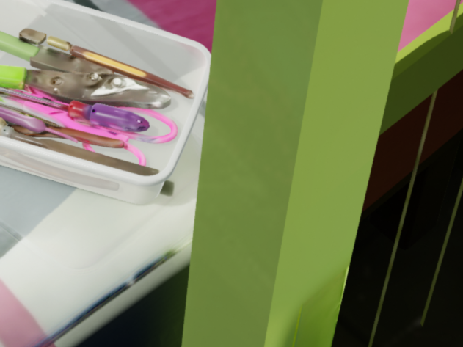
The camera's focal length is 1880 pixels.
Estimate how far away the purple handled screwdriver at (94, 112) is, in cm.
167.9
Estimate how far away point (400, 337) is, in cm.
207.7
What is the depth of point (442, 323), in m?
2.093
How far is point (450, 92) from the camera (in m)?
1.824
